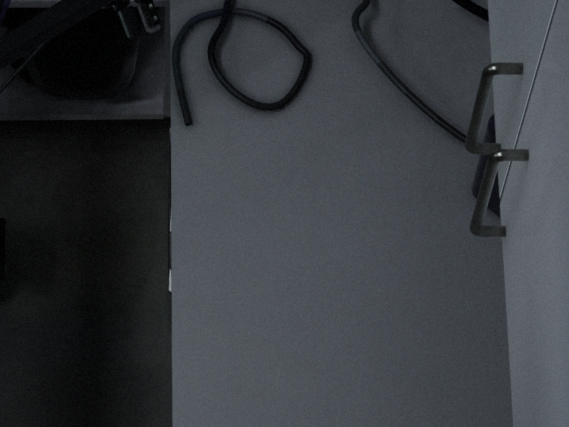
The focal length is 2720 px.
Find the distance between the surface at (307, 426) and the camera. I need it in meters. Leave out the unit.
3.01
closer one? the surface at (25, 248) / the cupboard door at (514, 35)
cupboard door at (514, 35)
the surface at (70, 381) further from lens than the surface at (406, 366)
Answer yes or no.
Yes.
Which is closer to the camera if you compare the surface at (173, 212) and the surface at (36, 63)?
surface at (173, 212)
